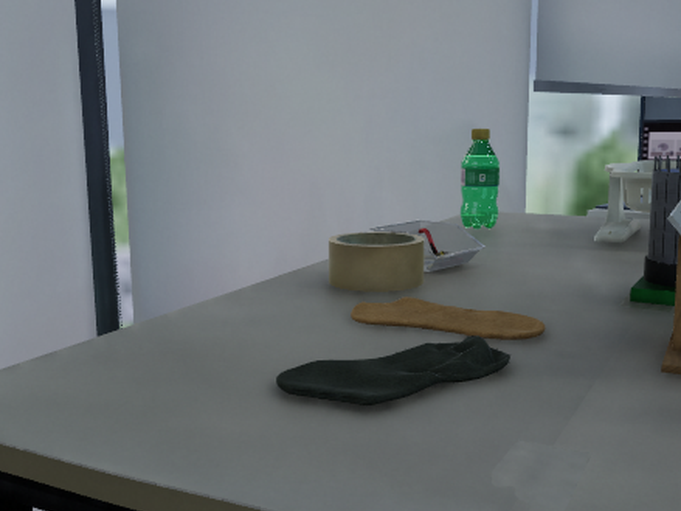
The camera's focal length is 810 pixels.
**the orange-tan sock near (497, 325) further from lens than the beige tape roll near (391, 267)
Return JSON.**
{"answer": false}

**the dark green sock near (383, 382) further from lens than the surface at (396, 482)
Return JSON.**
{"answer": true}

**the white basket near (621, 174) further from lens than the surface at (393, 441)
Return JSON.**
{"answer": true}

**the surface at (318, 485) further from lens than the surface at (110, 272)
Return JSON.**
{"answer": false}

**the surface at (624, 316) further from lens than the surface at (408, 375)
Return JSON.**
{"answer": true}

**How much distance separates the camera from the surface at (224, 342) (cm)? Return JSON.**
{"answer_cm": 67.1}

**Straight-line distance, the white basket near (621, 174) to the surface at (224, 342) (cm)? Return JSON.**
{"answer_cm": 67.0}

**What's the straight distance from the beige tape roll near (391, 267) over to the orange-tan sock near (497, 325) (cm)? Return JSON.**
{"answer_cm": 18.1}

